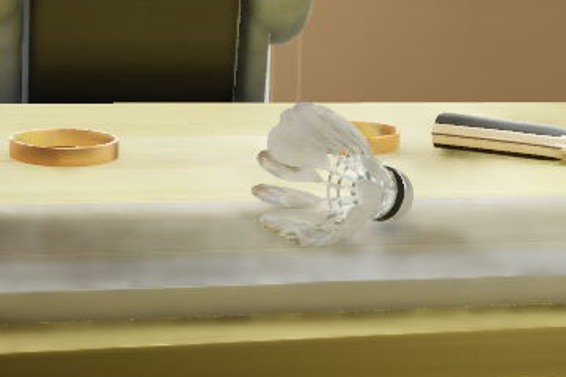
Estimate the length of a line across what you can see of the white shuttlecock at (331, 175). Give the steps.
Physical size ≈ 6.1 cm
Edges: (275, 234), (366, 140)
Size in pixels = √((366 - 275)² + (234 - 140)²) = 131 px
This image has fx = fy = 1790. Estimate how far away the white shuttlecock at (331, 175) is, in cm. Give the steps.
Depth = focal length × physical size / size in pixels = 1790 × 6.1 / 131 = 83.4 cm
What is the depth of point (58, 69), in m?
1.32
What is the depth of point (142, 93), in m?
1.35
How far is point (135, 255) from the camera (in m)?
0.79
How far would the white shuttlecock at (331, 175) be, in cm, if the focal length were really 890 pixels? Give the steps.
Depth = focal length × physical size / size in pixels = 890 × 6.1 / 131 = 41.4 cm
